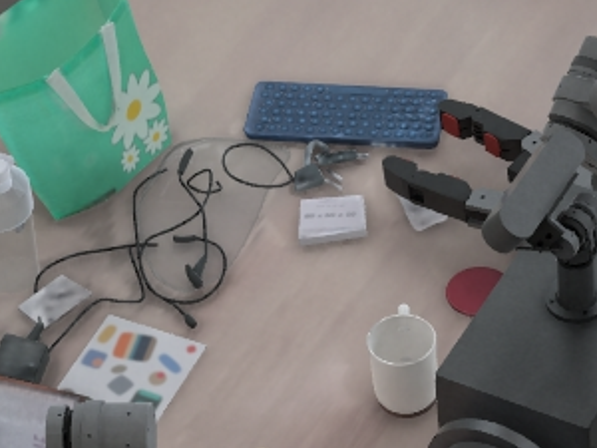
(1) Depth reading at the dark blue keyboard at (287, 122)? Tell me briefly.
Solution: About 4.54 metres from the camera.
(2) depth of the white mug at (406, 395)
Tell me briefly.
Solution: Roughly 4.12 metres.
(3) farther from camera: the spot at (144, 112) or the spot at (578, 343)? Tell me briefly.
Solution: The spot at (144, 112) is the more distant one.
